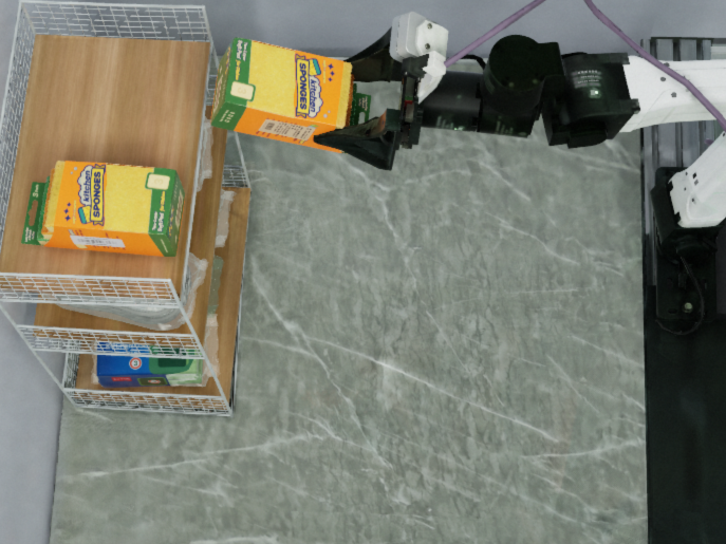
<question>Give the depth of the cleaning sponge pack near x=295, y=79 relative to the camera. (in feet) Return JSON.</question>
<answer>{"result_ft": 5.4}</answer>
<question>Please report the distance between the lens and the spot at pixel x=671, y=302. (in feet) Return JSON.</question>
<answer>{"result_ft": 6.9}</answer>
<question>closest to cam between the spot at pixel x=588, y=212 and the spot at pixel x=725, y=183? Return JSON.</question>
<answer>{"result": "spot at pixel x=725, y=183"}</answer>
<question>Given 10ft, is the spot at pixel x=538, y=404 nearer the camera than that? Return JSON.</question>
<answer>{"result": true}</answer>
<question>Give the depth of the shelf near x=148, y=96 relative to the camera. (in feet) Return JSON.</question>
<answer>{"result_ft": 5.9}</answer>
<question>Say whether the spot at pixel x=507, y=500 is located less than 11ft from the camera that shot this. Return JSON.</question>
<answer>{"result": true}</answer>
